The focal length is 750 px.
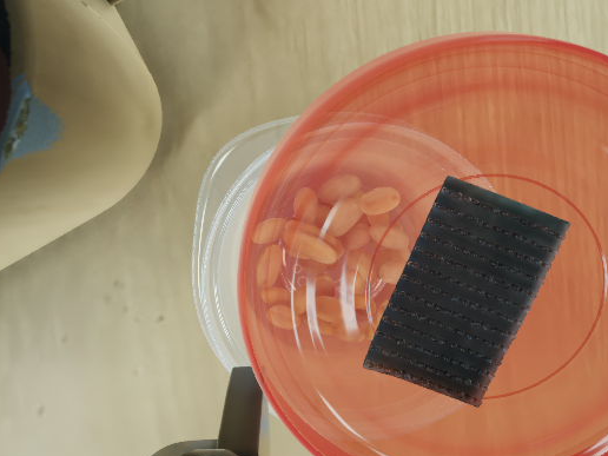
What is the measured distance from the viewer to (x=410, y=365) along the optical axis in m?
0.142

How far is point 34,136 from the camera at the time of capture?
4.64 inches

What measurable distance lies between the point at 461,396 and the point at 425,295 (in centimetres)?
2.1

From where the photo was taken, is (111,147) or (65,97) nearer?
(65,97)

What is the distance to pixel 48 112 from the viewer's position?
4.75 inches

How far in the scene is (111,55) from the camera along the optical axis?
0.161 metres

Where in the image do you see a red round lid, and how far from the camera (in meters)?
[471, 350], 0.141 meters

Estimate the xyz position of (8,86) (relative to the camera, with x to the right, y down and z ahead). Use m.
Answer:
(-0.041, -0.020, 0.104)

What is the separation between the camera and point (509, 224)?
13.5cm

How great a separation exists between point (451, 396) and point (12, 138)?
0.298 feet

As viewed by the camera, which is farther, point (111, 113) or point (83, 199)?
point (83, 199)

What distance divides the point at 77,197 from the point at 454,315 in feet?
0.301

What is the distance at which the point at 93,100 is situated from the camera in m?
0.146

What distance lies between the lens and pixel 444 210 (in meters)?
0.134

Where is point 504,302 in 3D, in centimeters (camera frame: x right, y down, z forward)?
(3.7, 1.4, 13.7)

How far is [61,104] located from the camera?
0.413 ft

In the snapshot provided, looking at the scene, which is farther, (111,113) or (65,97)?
(111,113)

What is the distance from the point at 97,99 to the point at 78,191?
0.029 meters
